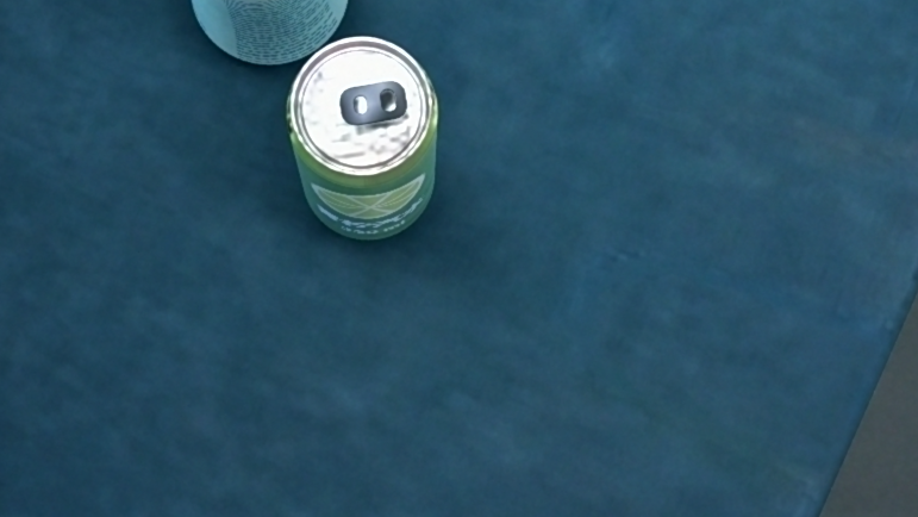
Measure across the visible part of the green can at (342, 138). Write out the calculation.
Actual size ≈ 5.4 cm
Edges: (290, 138), (436, 138)
Apparent size = 436 − 290 = 146 px
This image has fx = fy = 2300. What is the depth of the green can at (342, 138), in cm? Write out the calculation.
Depth = focal length × actual size / apparent size = 2300 × 5.4 / 146 = 85.1 cm
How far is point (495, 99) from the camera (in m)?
1.001
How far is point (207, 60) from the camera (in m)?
0.998
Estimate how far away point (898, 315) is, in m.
0.991
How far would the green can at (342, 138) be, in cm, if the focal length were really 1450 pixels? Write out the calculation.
Depth = focal length × actual size / apparent size = 1450 × 5.4 / 146 = 53.6 cm
